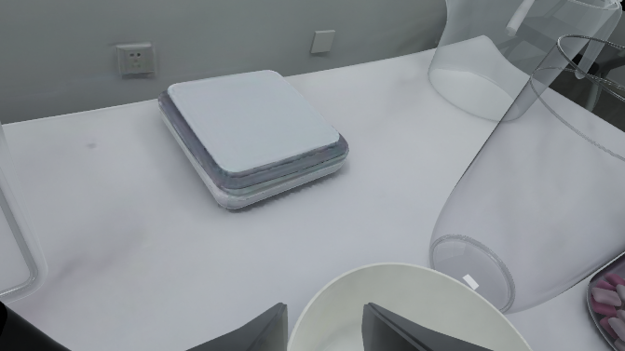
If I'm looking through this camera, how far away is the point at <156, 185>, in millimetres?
Approximately 252 mm.
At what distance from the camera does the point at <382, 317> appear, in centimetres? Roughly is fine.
The camera is 9 cm from the point at <382, 317>.
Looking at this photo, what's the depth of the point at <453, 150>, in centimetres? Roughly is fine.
Its depth is about 37 cm.
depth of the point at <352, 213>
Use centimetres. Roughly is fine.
It's about 28 cm away.
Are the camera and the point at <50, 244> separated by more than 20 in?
No.
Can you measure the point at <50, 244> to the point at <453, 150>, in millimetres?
~329 mm
